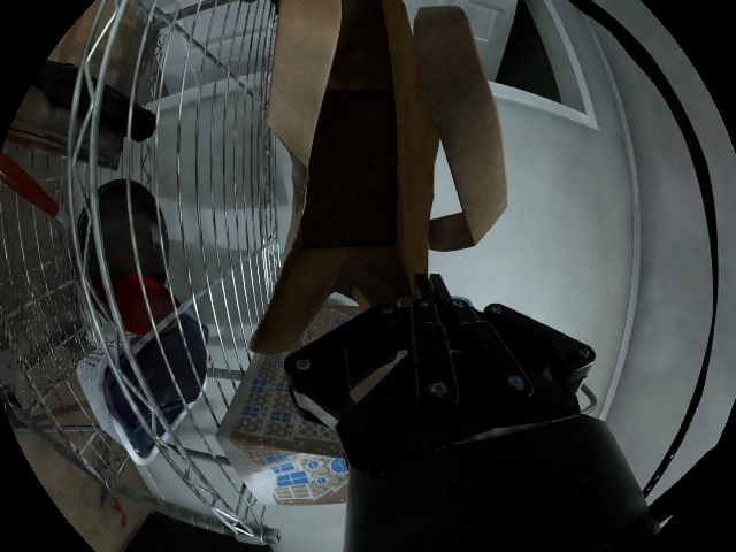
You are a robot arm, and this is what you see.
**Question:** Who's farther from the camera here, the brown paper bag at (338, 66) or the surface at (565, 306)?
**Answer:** The surface at (565, 306) is more distant.

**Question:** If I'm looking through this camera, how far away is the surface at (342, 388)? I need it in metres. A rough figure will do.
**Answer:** The surface at (342, 388) sits about 0.08 m away.

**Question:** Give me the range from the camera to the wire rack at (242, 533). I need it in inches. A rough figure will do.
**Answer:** About 8 in from the camera.

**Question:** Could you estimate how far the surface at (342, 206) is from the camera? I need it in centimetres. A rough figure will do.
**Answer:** 48 cm.

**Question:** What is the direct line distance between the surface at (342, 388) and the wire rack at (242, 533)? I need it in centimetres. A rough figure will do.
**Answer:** The distance is about 37 cm.

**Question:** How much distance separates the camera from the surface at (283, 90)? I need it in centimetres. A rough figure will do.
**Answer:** Approximately 6 cm.

